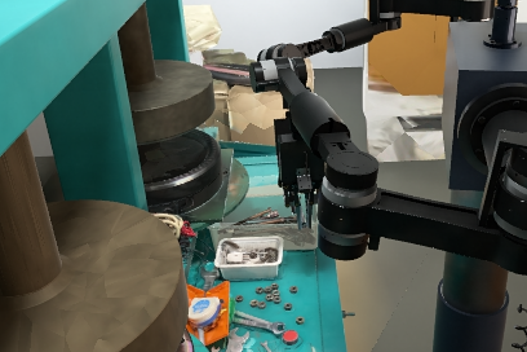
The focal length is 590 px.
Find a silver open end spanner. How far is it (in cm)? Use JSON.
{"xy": [239, 339], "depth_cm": 121.3}
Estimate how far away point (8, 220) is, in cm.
70.0
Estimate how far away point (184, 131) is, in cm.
132.4
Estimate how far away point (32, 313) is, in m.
0.73
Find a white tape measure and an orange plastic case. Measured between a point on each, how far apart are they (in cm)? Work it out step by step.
White tape measure: pixel (211, 308), depth ≈ 120.8 cm
Orange plastic case: pixel (220, 291), depth ≈ 130.6 cm
Difference across the image ≈ 1.1 cm
Depth difference = 130.6 − 120.8 = 9.8 cm
Total distance = √(difference across the image² + depth difference²) = √(1.1² + 9.8²) = 9.9 cm
